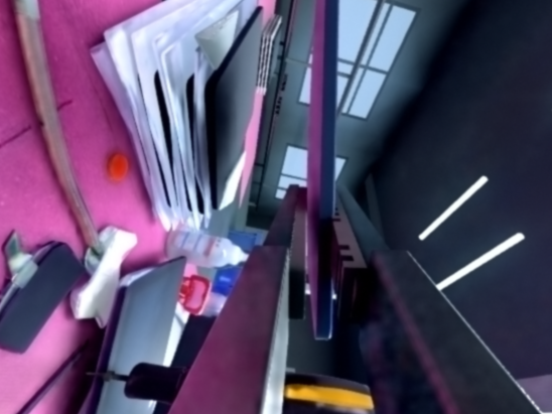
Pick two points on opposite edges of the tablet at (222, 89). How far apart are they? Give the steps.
Real span ≈ 18.7 cm
Edge pixels: (211, 201), (230, 13)
Span in the image = √((230 − 211)² + (201 − 13)²) = 189 px
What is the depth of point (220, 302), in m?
0.585
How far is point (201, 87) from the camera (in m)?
0.203
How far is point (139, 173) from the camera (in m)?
0.264
